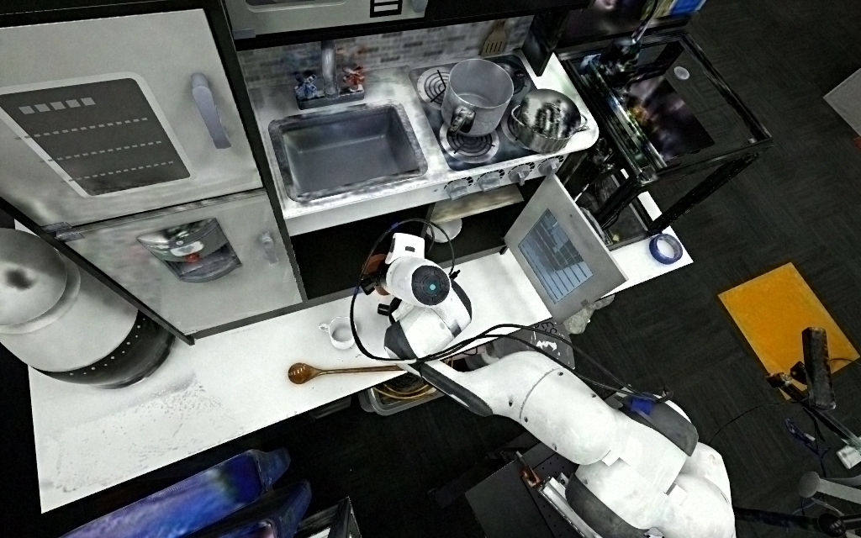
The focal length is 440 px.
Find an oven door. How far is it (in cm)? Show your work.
Position in the image: (569, 271)
Opposite edges: (530, 200), (595, 301)
Apparent span = √((595 - 530)² + (301 - 200)²) = 120 px
Physical span ≈ 28.8 cm
Depth = focal length × physical span / apparent span = 440 × 28.8 / 120 = 105.6 cm
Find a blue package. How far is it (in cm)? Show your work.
Position in the image: (226, 484)
Opposite edges: (170, 486), (191, 533)
Apparent span = √((191 - 170)² + (533 - 486)²) = 51 px
Physical span ≈ 9.9 cm
Depth = focal length × physical span / apparent span = 440 × 9.9 / 51 = 85.4 cm
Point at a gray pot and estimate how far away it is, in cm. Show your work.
Position in the image: (484, 84)
Opposite edges: (468, 136), (486, 60)
Apparent span = √((486 - 468)² + (136 - 60)²) = 78 px
Physical span ≈ 14.2 cm
Depth = focal length × physical span / apparent span = 440 × 14.2 / 78 = 80.1 cm
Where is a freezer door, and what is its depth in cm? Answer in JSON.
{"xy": [149, 128], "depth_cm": 49.0}
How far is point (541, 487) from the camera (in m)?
1.162
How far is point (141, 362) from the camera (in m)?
0.995
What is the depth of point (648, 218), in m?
1.471
